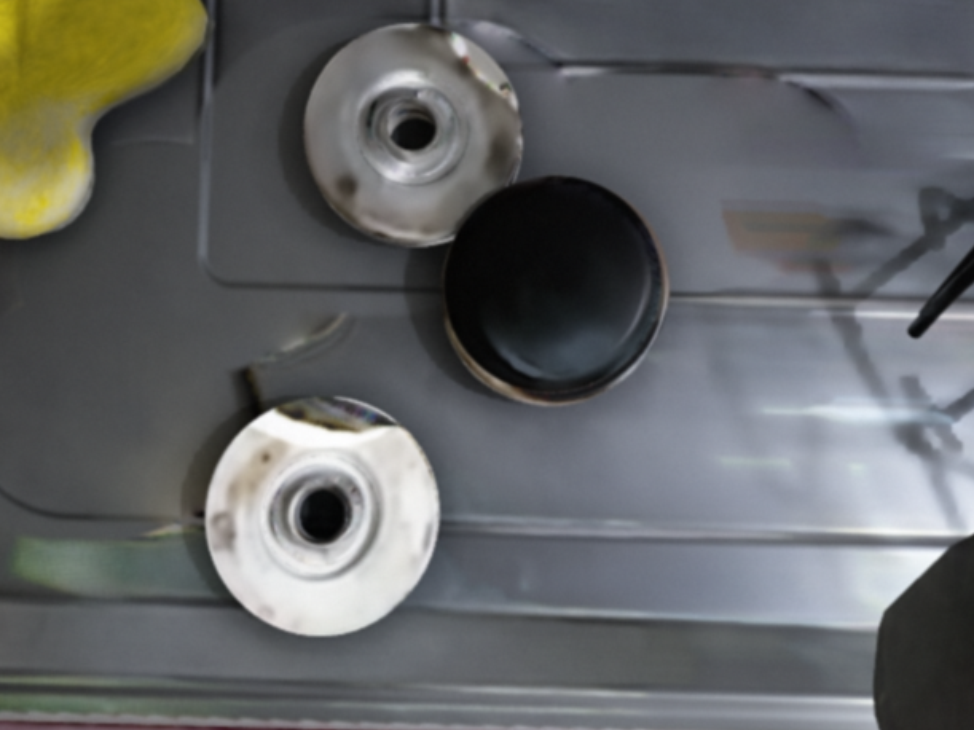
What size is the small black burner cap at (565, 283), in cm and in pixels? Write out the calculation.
True size ~ 6.4 cm
Edges: (443, 283), (661, 283)
Apparent size = 661 - 443 = 218 px
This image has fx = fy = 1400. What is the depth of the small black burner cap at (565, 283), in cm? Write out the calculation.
Depth = focal length * true size / apparent size = 1400 * 6.4 / 218 = 41.1 cm
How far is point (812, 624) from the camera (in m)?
0.426
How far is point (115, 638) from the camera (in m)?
0.424
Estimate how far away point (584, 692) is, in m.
0.417
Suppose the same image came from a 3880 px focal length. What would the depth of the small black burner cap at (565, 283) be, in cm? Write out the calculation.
Depth = focal length * true size / apparent size = 3880 * 6.4 / 218 = 113.9 cm
